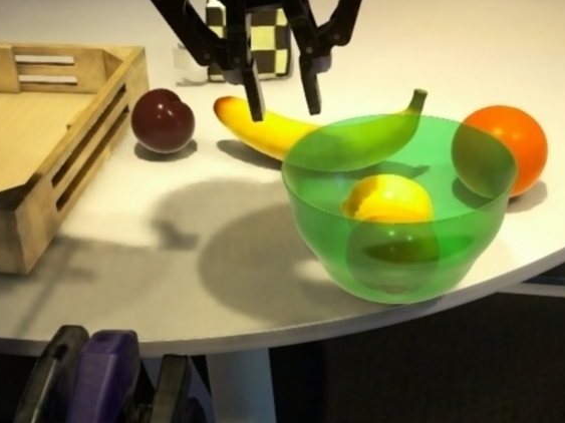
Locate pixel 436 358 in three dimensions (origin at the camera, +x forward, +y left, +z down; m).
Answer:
(1.756, -0.270, 0.259)

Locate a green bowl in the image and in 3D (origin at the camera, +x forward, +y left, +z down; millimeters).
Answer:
[360, 257], at (608, -48, 28)

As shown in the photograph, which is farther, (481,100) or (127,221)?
(481,100)

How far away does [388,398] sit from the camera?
167.2 cm

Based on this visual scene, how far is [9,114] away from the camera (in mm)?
925

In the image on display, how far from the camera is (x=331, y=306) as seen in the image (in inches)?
25.94

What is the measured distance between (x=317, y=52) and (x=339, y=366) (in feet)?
3.937

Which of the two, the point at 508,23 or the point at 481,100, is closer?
the point at 481,100

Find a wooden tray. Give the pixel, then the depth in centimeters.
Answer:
[7,148], 86.5 centimeters

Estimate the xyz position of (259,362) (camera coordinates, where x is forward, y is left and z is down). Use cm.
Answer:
(123.3, 2.9, 18.7)

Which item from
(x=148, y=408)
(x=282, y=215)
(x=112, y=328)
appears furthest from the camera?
(x=282, y=215)

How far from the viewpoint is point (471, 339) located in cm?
179.7

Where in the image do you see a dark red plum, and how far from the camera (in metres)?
(152, 116), 0.822 metres

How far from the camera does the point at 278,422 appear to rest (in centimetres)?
163.4

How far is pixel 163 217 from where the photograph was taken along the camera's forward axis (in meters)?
0.766

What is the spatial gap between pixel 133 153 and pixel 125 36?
0.286 m

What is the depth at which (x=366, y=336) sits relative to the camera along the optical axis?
71.58 inches

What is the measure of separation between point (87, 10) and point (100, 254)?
0.540 m

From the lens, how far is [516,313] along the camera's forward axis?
73.13 inches

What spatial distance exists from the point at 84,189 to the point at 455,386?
41.16 inches
